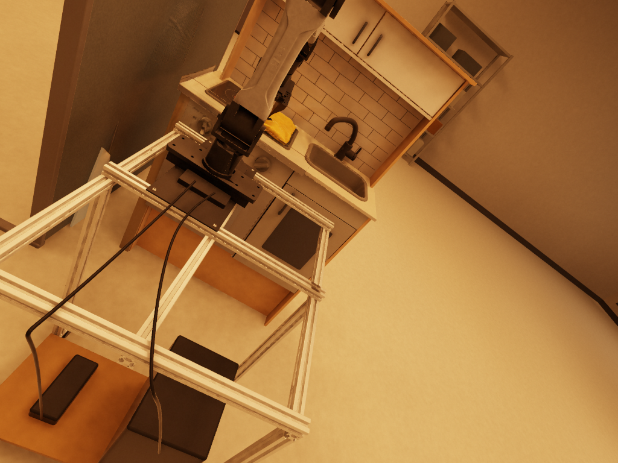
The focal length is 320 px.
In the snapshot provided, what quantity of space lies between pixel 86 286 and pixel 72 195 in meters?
0.69

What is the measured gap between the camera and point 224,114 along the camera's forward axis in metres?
0.60

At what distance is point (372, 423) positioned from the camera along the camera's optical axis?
1318 mm

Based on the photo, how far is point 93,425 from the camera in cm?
75.0

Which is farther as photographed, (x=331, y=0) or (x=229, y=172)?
(x=229, y=172)

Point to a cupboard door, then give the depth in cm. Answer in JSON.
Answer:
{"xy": [427, 90], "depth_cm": 95.3}

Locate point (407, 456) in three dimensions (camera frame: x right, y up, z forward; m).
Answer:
(0.401, -0.915, 1.308)

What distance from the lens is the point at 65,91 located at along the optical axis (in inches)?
28.86

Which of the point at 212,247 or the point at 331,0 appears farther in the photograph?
the point at 212,247

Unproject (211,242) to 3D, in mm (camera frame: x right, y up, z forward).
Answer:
(-179, -19, 593)

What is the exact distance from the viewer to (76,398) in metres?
0.77

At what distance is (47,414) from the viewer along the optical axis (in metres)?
0.69

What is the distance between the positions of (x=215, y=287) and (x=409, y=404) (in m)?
1.05

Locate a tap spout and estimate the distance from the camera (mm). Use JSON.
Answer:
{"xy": [352, 122], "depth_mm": 1022}

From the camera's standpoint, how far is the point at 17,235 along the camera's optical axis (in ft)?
1.36

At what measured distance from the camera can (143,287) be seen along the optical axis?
3.747ft

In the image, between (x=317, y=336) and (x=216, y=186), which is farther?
(x=317, y=336)

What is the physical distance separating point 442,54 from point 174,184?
2.545 ft

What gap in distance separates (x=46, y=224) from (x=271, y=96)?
39.6cm
